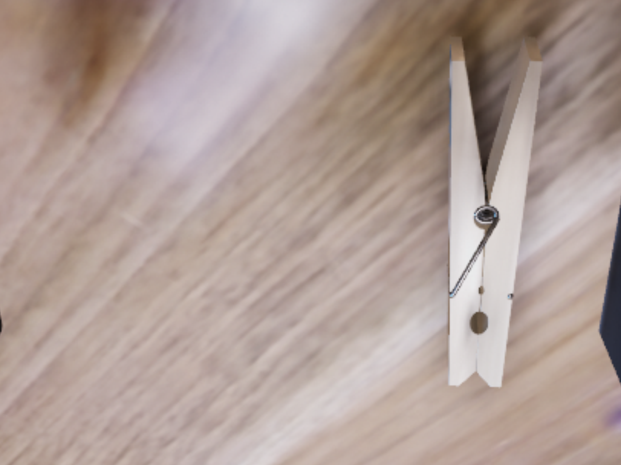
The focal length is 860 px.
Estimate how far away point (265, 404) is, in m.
0.193
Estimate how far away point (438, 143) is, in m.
0.156
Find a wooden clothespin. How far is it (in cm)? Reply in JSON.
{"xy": [490, 283], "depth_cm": 15.9}
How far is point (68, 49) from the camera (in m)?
0.151
